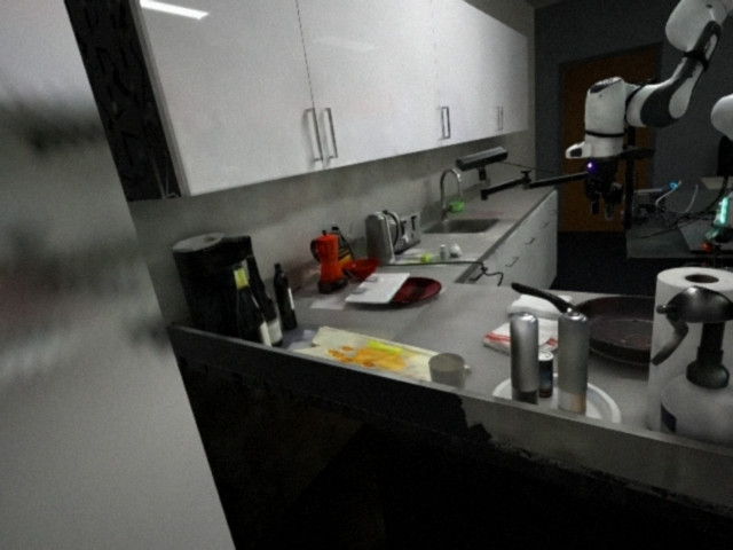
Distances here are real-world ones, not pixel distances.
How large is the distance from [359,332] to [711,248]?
3.450 feet

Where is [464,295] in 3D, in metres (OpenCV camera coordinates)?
(0.350, 0.072, 1.433)

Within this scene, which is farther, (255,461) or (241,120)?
(255,461)

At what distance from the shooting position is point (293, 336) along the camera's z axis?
1.297m

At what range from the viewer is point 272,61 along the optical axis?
118.3cm

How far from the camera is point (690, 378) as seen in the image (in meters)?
0.576

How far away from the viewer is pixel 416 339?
1.161 meters

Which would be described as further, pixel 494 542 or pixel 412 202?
pixel 412 202

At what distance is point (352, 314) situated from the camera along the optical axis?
4.602 feet

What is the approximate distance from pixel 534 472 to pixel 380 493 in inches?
24.97

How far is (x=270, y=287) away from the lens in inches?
62.73

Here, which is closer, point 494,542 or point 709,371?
point 709,371

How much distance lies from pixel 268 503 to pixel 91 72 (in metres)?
1.637

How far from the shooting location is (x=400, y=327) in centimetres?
125.4

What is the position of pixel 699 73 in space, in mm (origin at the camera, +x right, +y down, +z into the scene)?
(773, -467, 932)

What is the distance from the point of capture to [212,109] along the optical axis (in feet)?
3.377

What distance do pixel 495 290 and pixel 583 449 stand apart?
82.3cm
